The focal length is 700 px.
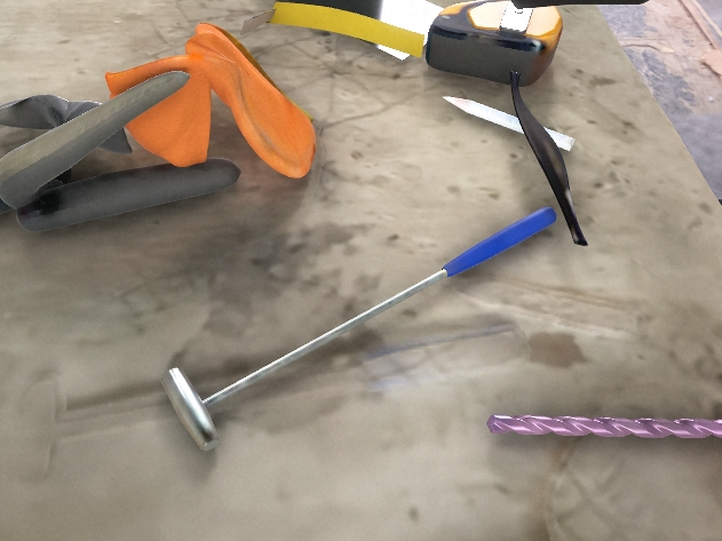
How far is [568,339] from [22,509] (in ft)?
0.787

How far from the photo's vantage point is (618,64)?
469 millimetres

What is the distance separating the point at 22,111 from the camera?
1.228 feet

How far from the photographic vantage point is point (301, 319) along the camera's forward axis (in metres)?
0.325

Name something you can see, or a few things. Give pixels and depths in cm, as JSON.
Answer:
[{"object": "orange tape measure", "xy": [466, 29], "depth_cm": 43.2}, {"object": "pink twisted rod", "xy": [608, 423], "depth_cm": 28.6}, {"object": "white pencil", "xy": [465, 104], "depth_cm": 42.3}]

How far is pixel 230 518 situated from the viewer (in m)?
0.265

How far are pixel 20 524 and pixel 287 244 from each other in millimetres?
170

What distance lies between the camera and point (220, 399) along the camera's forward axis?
290mm

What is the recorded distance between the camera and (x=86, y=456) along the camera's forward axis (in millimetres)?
278

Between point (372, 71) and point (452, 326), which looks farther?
point (372, 71)

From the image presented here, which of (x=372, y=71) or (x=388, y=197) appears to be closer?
(x=388, y=197)

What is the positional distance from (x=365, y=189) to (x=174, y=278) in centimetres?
11.4

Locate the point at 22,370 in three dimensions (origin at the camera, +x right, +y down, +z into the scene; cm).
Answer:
(-14.7, 4.3, 30.3)

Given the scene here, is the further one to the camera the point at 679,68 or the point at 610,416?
the point at 679,68

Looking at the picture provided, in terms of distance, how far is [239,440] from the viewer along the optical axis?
0.935 ft

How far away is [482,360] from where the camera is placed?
31.4cm

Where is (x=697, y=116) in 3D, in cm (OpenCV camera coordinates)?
(86.5, -39.7, 178.8)

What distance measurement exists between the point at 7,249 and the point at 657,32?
6.902 feet
